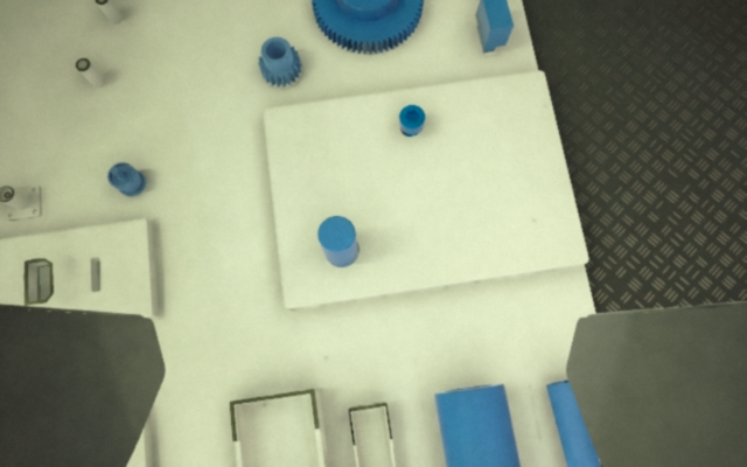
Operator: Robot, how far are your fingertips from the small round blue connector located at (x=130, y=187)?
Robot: The Euclidean distance from the gripper fingertips to the small round blue connector located at (x=130, y=187) is 24.2cm.
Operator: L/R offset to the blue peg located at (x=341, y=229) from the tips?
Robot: The left/right displacement of the blue peg located at (x=341, y=229) relative to the tool tip is 1.3cm left.
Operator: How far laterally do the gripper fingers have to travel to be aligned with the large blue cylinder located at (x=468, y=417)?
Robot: The TCP must translate sideways to align with the large blue cylinder located at (x=468, y=417), by 4.2cm right.
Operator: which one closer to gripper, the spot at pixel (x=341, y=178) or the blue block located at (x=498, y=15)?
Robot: Among the spot at pixel (x=341, y=178) and the blue block located at (x=498, y=15), the end effector's fingertips are closer to the spot at pixel (x=341, y=178).
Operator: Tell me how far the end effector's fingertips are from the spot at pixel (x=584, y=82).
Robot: Distance from the claw tips to the spot at pixel (x=584, y=82) is estimated at 28.8cm.
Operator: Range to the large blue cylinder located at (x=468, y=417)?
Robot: The large blue cylinder located at (x=468, y=417) has a depth from the camera of 25.1cm.
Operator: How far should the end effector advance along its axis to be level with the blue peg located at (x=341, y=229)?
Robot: For the fingertips to be even with the blue peg located at (x=341, y=229), the arm must advance 14.5cm.
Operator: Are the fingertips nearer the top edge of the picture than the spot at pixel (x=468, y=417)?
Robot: Yes.
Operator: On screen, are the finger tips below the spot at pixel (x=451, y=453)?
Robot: No.
